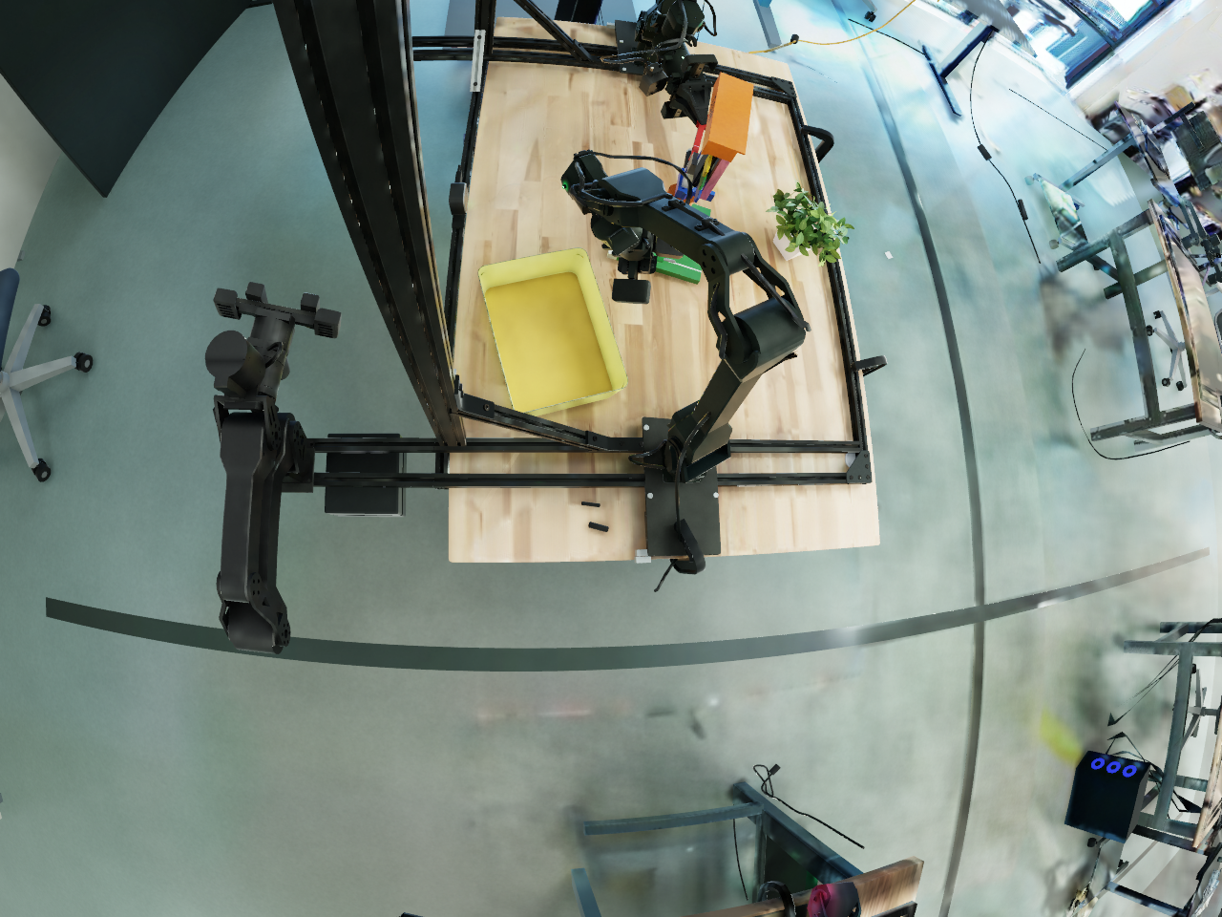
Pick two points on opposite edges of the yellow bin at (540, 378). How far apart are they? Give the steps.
True span ≈ 18.6 cm
Opposite edges: (495, 345), (608, 315)
Span in the image = √((608 - 495)² + (345 - 315)²) = 117 px
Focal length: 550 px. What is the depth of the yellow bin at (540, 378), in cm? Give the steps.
Depth = focal length × true span / span in the image = 550 × 18.6 / 117 = 87.4 cm
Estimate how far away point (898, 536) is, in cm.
186.5
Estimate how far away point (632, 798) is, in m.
1.512
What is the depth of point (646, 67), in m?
0.754
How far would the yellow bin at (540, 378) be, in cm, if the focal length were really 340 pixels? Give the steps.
Depth = focal length × true span / span in the image = 340 × 18.6 / 117 = 54.1 cm
